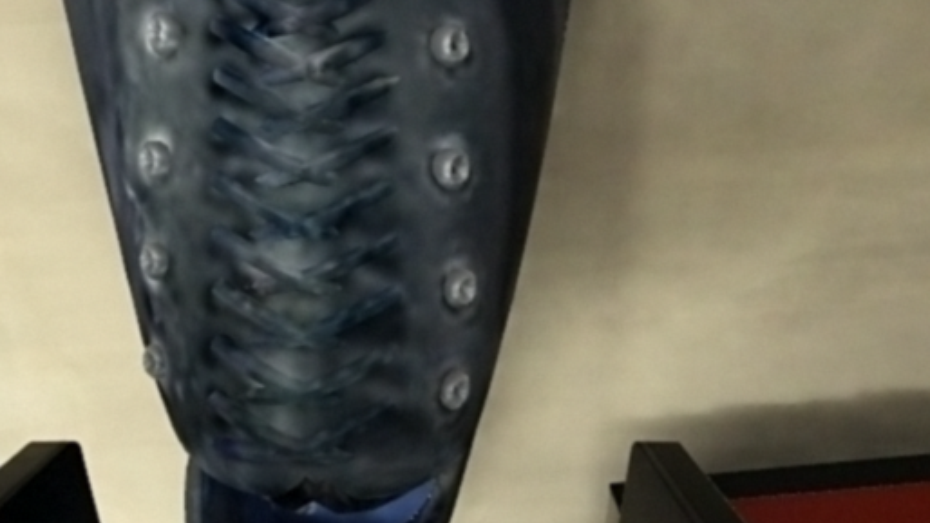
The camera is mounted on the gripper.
Relative to the gripper, the spot at x=692, y=333 is on the right.
